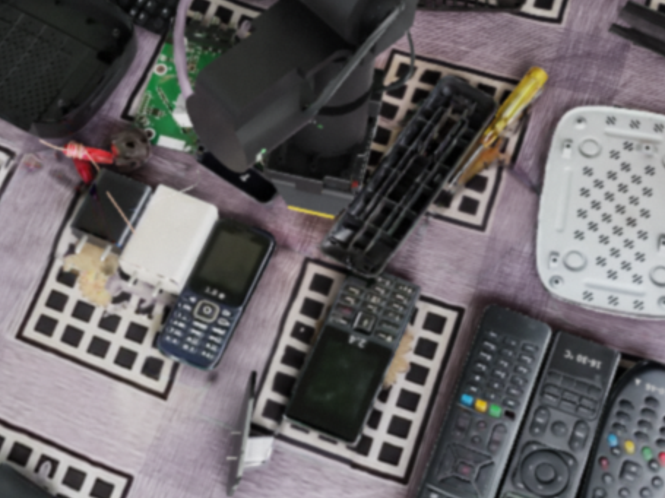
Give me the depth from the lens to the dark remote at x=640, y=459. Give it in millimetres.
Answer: 821 mm
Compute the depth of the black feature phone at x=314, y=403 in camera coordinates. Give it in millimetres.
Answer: 846 mm
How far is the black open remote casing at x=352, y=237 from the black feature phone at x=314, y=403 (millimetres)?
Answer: 134 mm
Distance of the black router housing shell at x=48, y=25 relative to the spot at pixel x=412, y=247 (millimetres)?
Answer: 358 mm
